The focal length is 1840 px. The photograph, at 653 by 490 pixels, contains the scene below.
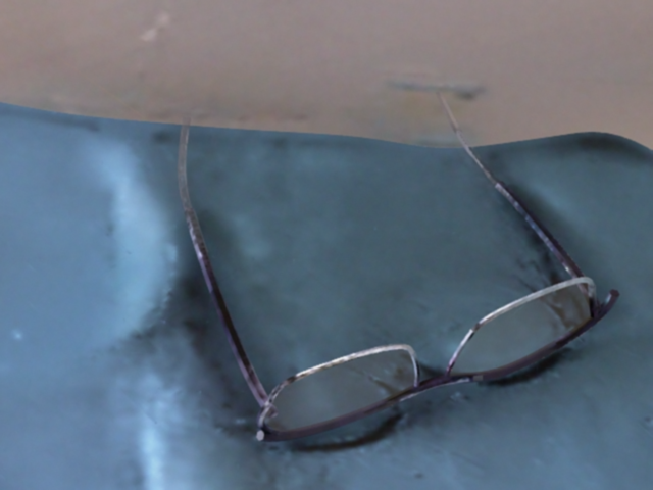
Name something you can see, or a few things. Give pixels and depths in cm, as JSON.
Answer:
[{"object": "eyeglasses", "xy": [377, 387], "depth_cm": 66.5}]

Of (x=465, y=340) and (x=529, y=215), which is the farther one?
(x=529, y=215)

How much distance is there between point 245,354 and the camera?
2.196ft

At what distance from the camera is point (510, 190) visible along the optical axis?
0.74m

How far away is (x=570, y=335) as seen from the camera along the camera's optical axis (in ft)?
2.28

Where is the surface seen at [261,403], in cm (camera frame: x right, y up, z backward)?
(-2.3, -5.7, -65.6)

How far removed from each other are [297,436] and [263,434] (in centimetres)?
1.4

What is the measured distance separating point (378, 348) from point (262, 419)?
48 mm

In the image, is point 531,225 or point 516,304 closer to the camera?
point 516,304

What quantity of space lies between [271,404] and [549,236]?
14.1cm

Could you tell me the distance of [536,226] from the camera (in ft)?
2.37

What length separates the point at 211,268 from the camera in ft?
2.30

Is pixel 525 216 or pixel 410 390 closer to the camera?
pixel 410 390

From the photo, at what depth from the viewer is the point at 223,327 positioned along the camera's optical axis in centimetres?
68.1

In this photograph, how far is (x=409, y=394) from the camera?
674 millimetres

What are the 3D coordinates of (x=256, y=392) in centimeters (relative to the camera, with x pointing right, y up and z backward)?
(-2.5, -5.3, -65.8)

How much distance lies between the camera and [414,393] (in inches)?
26.53

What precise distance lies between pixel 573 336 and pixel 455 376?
0.05m
